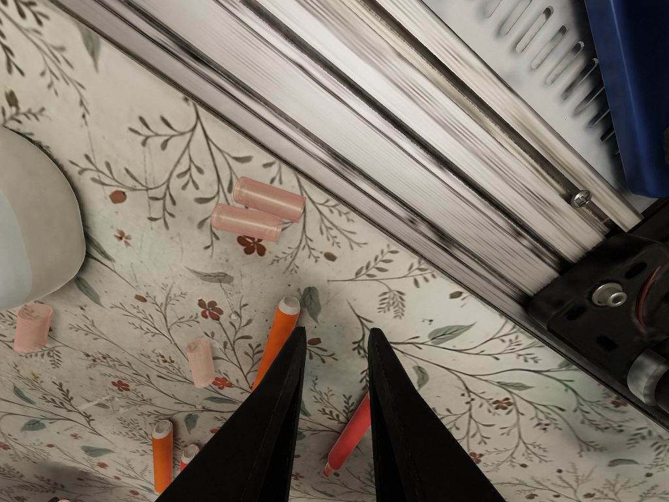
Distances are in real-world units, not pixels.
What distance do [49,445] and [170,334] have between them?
0.222m

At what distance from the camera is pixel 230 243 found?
0.146 meters

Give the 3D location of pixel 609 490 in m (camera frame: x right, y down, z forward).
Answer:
(0.282, 0.245, 0.238)

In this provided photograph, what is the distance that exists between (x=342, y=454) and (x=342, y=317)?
0.135 metres

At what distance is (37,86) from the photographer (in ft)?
0.380

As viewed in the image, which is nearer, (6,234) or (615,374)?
(6,234)

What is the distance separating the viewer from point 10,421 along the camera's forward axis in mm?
223

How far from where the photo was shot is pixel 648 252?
12.1 centimetres

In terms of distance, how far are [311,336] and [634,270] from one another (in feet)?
0.641

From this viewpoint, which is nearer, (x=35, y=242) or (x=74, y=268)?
(x=35, y=242)

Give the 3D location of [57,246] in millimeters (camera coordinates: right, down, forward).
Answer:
(-150, -3, 126)

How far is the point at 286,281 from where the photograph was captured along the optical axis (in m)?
0.155

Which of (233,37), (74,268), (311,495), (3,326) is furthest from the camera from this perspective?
(311,495)

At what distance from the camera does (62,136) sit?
0.408 feet

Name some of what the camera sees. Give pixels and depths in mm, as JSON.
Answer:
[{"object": "pink pen cap", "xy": [206, 371], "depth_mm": 171}, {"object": "orange pen", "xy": [162, 457], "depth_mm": 212}, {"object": "red pen", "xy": [362, 421], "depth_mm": 185}]

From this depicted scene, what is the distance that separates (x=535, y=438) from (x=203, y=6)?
38.2 cm

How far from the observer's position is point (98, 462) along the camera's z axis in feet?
0.806

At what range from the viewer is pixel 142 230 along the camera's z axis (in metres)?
0.144
